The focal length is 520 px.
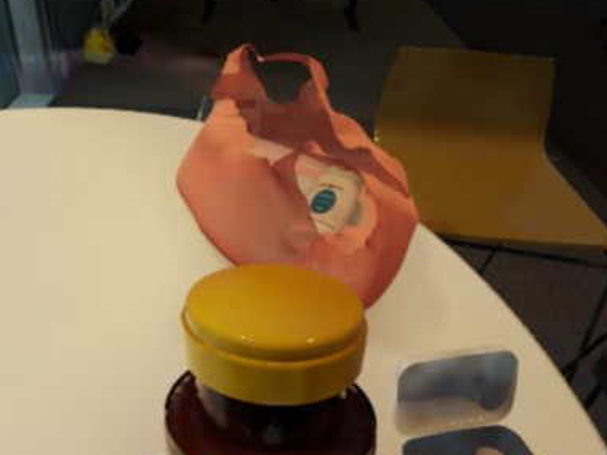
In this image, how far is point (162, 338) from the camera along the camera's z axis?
383mm

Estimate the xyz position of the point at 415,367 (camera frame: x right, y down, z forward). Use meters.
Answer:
(0.049, 0.063, 0.254)

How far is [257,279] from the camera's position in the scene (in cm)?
12.2

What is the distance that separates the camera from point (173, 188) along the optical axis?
53.7 centimetres

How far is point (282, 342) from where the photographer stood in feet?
0.325

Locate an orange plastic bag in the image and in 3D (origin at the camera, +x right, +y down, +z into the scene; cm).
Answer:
[233,130], at (-6.1, -8.2, 42.9)

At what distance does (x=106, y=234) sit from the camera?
467mm

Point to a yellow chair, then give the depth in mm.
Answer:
[502,183], 1281 mm

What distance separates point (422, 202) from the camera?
115.3 centimetres

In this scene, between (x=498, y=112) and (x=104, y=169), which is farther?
(x=498, y=112)

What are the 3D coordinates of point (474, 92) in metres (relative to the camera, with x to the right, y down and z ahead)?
(0.408, -0.335, 1.337)

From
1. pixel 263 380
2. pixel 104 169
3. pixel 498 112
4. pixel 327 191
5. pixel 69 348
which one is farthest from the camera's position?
pixel 498 112

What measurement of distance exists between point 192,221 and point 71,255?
11.6 centimetres

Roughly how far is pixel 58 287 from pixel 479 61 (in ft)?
3.855

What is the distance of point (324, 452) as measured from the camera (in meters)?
0.111

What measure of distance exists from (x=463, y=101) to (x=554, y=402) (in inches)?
42.39

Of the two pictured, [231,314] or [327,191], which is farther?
[327,191]

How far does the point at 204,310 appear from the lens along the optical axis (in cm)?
10.7

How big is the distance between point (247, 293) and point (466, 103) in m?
1.338
